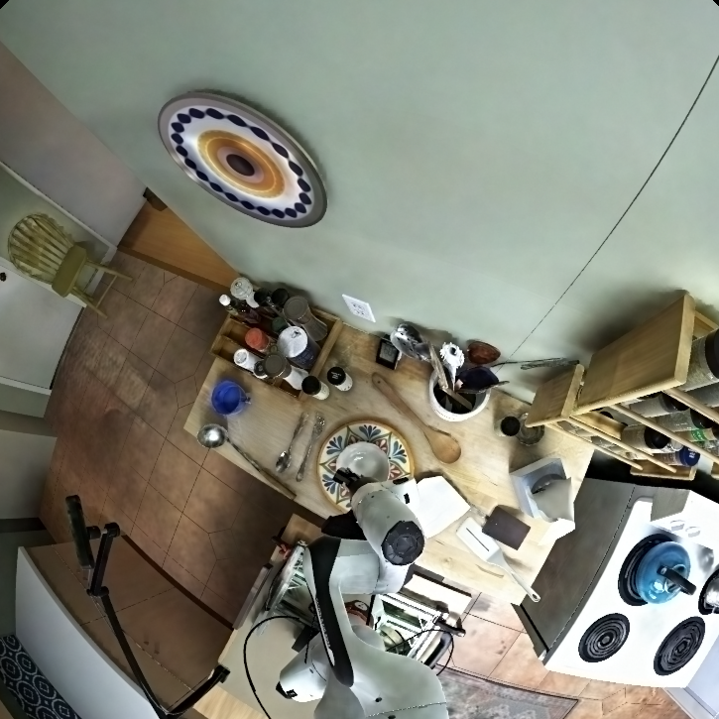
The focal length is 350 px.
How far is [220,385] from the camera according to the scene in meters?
1.031

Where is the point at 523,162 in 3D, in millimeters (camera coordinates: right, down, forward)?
(130, -158, 229)

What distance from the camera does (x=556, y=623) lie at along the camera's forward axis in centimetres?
77.0

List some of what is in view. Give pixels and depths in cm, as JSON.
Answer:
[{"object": "white spatula", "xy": [493, 555], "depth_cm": 80.0}, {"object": "wooden spice shelf", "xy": [649, 360], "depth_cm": 26.8}, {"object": "long wooden spoon", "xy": [445, 446], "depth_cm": 90.4}, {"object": "blue container", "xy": [224, 402], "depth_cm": 105.8}]

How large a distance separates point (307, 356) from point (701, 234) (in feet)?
2.866

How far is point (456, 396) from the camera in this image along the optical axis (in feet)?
2.779

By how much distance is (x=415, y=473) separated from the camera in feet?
2.972

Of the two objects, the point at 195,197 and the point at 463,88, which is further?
the point at 195,197

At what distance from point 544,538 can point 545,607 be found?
707 mm

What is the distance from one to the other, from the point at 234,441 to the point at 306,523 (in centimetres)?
33.6

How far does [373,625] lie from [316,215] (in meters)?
0.909

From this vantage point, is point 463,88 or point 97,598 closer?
point 463,88

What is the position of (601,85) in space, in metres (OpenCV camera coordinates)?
(0.145, -0.167, 0.130)

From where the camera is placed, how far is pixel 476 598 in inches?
59.83

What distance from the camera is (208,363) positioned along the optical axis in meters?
2.161

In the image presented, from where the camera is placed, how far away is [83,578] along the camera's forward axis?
1.250 metres

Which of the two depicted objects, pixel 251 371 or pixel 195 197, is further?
pixel 251 371

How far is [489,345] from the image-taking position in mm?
649
